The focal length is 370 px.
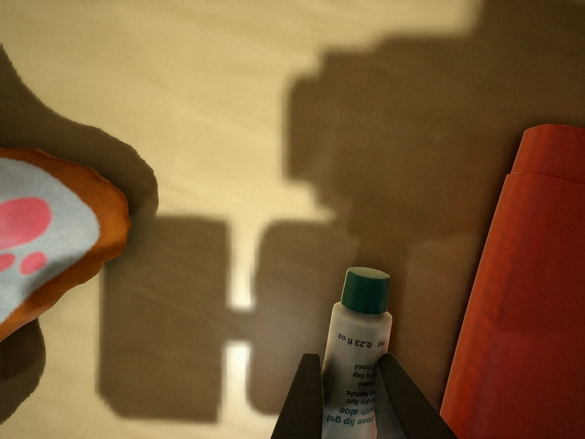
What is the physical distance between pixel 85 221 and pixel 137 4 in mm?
73

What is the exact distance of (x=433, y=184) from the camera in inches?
4.59

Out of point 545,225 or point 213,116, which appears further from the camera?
point 213,116

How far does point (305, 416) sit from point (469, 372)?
0.181 ft

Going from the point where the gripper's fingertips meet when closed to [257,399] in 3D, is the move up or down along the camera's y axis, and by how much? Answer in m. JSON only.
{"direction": "down", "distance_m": 0.023}

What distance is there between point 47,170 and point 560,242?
13.3cm

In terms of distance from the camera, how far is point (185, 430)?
12.7 centimetres

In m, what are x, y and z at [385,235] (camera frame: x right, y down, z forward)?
(0.030, 0.005, 0.118)

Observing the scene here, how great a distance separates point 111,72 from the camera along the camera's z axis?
122mm

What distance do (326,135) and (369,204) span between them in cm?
2.6

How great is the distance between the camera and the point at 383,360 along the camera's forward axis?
0.09m

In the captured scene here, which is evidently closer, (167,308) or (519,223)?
(519,223)

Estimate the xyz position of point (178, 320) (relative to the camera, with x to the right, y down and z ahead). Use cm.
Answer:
(-3.8, 3.4, 12.5)

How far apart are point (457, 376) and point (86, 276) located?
0.359ft

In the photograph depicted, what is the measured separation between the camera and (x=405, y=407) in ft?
0.24

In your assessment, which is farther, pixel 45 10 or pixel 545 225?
pixel 45 10

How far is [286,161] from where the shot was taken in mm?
119

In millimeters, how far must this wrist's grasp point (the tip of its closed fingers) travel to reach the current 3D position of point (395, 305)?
34

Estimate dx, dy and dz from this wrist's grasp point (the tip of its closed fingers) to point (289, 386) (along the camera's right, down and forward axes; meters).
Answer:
(-0.013, 0.018, 0.029)

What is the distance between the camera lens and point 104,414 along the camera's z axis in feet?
0.42

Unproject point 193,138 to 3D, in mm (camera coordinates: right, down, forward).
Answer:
(-32, -26, 121)

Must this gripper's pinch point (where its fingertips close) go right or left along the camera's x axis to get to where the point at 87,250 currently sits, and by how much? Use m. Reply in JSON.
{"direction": "left", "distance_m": 0.067}

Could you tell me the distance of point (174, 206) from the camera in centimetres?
12.3

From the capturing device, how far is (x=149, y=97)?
4.77 inches

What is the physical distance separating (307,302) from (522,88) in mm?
94
